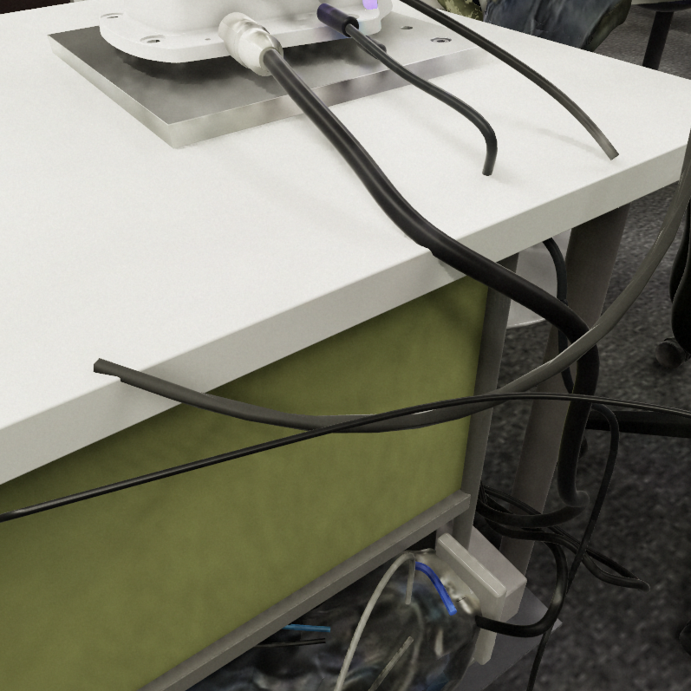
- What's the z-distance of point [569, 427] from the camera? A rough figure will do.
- around 34 cm
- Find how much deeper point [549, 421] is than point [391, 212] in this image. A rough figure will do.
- around 35 cm
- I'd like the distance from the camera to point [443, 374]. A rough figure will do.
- around 45 cm
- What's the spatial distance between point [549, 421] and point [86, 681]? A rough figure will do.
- around 47 cm
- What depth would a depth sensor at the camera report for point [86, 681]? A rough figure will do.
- around 39 cm
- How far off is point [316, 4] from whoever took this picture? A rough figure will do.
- around 46 cm
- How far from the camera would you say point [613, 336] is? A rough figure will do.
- around 142 cm
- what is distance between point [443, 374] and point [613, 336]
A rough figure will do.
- around 111 cm
